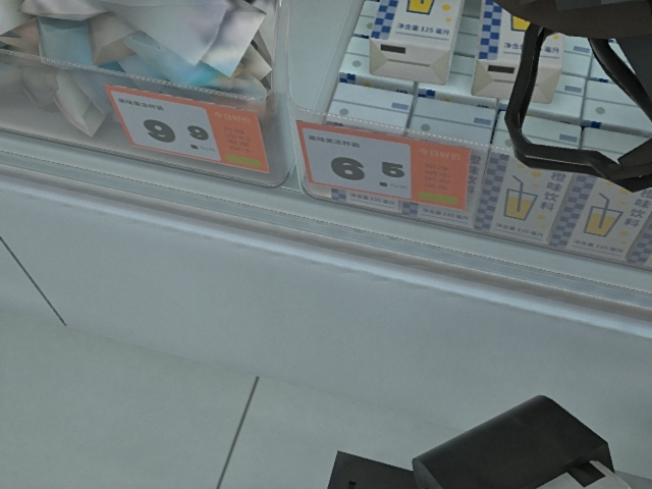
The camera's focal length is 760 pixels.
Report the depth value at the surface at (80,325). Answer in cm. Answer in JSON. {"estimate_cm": 94.1}
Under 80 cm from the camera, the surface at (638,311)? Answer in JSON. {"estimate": true}
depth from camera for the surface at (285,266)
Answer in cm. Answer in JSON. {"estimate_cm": 65.8}
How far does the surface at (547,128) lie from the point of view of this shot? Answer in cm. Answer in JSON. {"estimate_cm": 44.8}
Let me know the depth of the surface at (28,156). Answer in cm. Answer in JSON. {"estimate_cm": 61.3}
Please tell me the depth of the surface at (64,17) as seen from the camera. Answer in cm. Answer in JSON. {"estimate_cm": 48.7}
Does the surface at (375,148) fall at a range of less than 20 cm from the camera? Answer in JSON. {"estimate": false}
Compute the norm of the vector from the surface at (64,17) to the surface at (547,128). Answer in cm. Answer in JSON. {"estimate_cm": 31.1}
